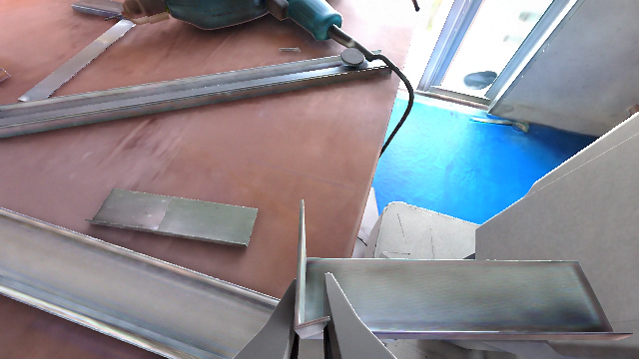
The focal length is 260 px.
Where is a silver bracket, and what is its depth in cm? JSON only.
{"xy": [431, 293], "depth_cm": 14.2}
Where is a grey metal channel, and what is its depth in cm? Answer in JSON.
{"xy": [23, 121], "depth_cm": 26.1}
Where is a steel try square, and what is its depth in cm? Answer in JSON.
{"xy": [71, 67], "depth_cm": 31.1}
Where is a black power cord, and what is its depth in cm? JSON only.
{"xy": [407, 84], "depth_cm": 30.8}
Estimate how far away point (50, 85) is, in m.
0.294
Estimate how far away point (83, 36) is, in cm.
34.9
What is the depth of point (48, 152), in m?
0.250
